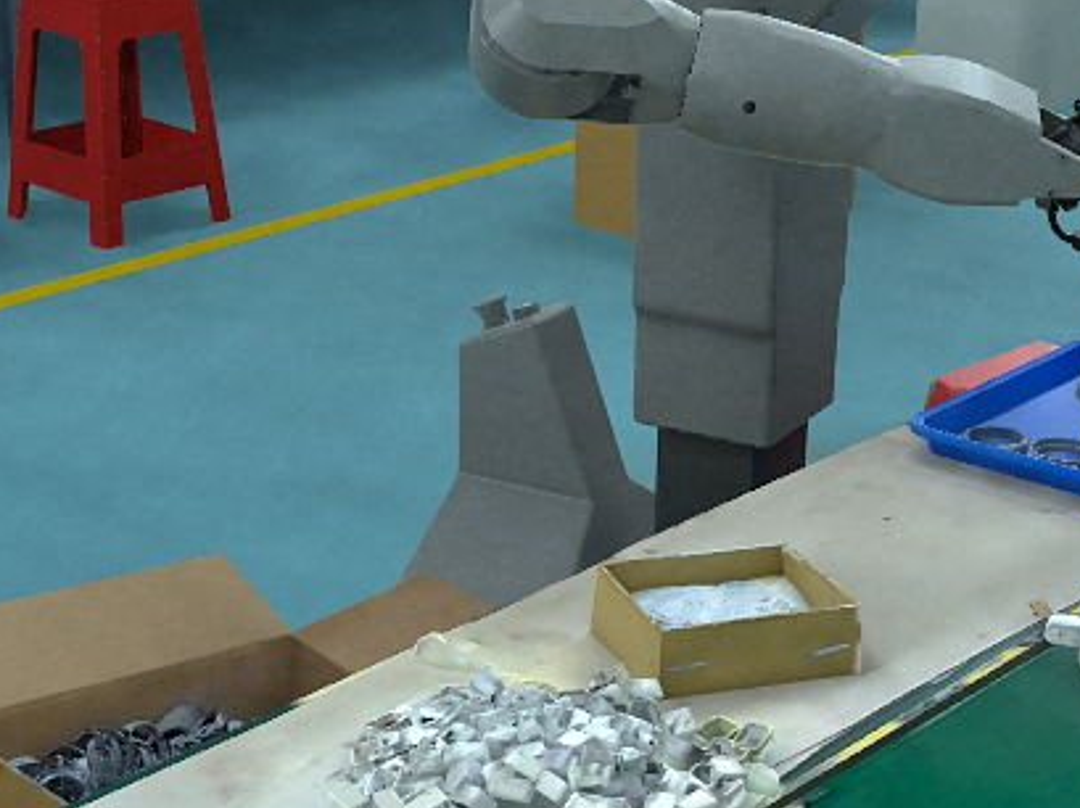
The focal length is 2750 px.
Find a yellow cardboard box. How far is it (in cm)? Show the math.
Location: (735, 656)
Endpoints: (594, 636), (860, 603)
Apparent span = sqrt((860 - 594)**2 + (636 - 603)**2) = 268 px
Actual span ~ 19.9 cm
Distance from the camera = focal length * actual span / apparent span = 2750 * 19.9 / 268 = 204.2 cm
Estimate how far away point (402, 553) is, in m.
4.008
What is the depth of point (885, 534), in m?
2.241
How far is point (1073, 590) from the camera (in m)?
2.150
